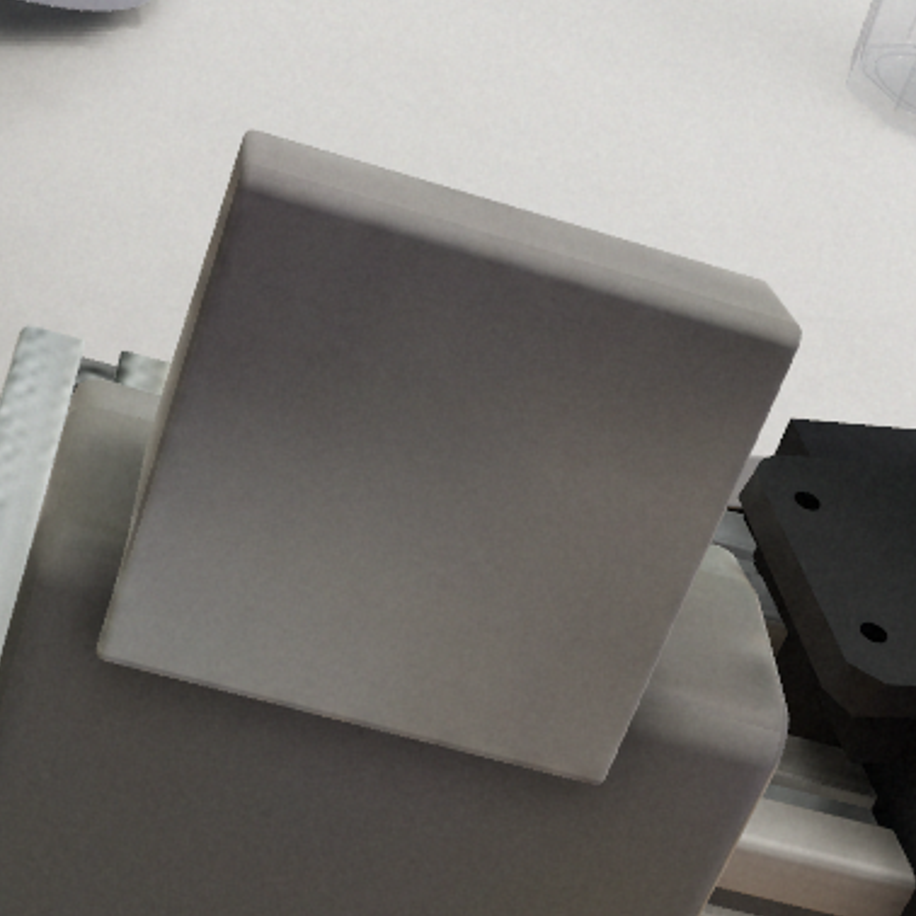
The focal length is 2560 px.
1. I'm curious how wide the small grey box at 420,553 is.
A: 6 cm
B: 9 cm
A
